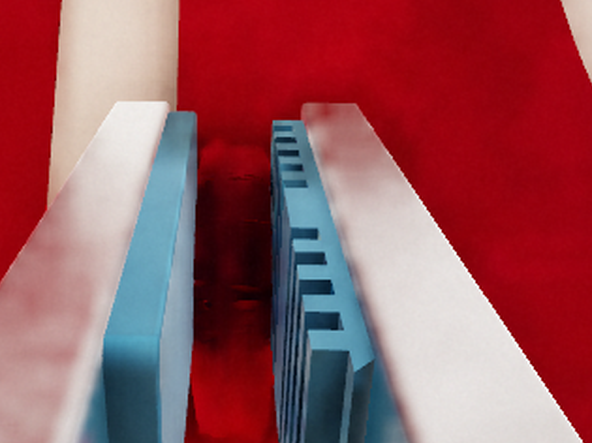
* **pixel (207, 244) range from camera:** 0.075 meters
* **pixel (209, 231) observed depth:** 0.076 meters
* **depth reading for pixel (59, 254):** 0.045 meters
